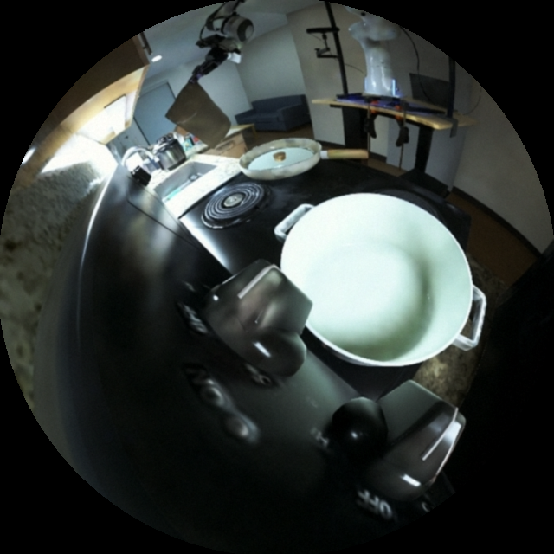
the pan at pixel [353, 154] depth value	17.7 inches
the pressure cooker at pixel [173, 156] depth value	44.7 inches
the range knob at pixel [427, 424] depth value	1.1 inches
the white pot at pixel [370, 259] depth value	12.4 inches
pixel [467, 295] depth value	5.7 inches
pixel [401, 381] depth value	8.1 inches
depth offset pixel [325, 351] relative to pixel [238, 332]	8.3 inches
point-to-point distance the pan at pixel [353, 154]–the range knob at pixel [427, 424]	23.7 inches
